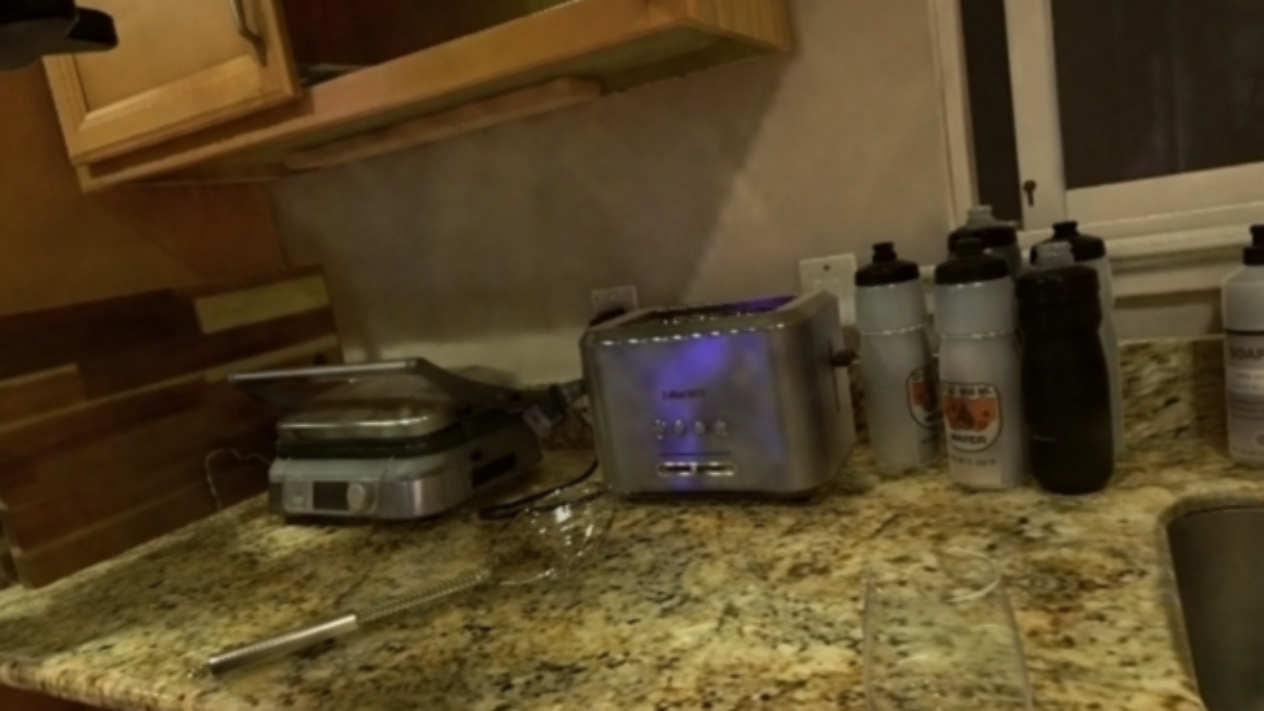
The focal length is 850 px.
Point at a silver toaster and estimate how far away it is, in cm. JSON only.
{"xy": [786, 375], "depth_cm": 82.4}
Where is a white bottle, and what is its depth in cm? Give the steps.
Location: (967, 344)
Edges: (973, 282), (991, 487)
Size in the image = √((991 - 973)² + (487 - 282)²) = 206 px
Actual size ≈ 19.6 cm
Depth = focal length · actual size / size in the image = 850 · 19.6 / 206 = 80.9 cm
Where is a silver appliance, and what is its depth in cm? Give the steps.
Location: (379, 435)
Edges: (278, 433), (541, 445)
Size in the image = √((541 - 278)² + (445 - 433)²) = 263 px
Actual size ≈ 33.9 cm
Depth = focal length · actual size / size in the image = 850 · 33.9 / 263 = 109.6 cm
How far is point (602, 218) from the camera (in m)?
1.14
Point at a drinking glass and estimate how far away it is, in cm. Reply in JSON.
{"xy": [957, 692], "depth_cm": 41.2}
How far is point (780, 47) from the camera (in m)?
0.94
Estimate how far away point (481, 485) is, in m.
1.05
